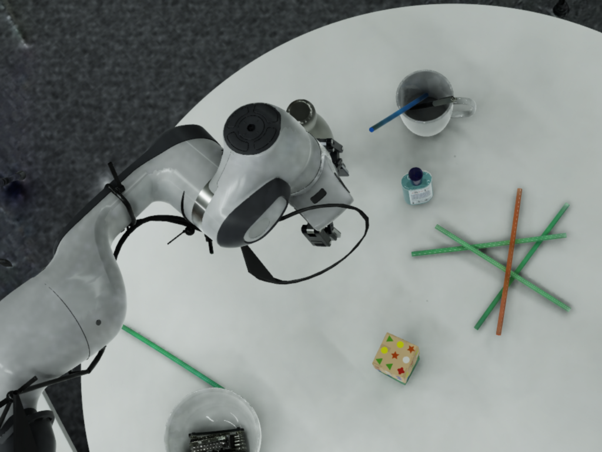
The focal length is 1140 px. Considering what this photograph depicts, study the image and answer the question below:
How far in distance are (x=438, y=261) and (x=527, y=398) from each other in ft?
0.855

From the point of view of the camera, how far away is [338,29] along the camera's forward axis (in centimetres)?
199.7

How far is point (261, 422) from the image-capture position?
6.000 ft

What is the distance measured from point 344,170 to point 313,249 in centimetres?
29.8

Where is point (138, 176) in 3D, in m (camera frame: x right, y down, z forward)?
(-0.197, -0.060, 1.381)

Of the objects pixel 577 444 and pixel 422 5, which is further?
pixel 422 5

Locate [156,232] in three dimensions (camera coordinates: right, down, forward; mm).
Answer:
(-248, 11, 1943)

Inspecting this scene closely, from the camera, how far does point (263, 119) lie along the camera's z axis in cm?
133.3

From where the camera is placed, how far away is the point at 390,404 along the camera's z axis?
5.930 feet

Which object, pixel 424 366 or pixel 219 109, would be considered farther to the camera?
pixel 219 109

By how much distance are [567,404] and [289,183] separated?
65.4 cm

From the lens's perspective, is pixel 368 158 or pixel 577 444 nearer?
pixel 577 444

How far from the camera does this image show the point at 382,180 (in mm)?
1910

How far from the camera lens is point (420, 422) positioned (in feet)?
5.883

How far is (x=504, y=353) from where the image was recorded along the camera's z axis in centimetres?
180.4

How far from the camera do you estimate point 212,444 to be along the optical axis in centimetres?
178.5

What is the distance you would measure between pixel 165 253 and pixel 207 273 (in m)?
0.083
